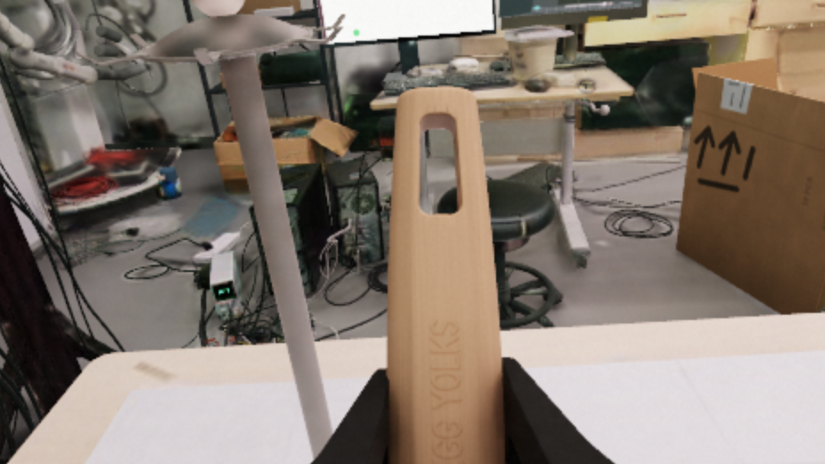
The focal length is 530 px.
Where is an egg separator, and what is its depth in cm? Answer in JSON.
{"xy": [424, 445], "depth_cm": 9.7}
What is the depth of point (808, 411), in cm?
48.6
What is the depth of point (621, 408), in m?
0.508
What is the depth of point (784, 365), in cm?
54.0
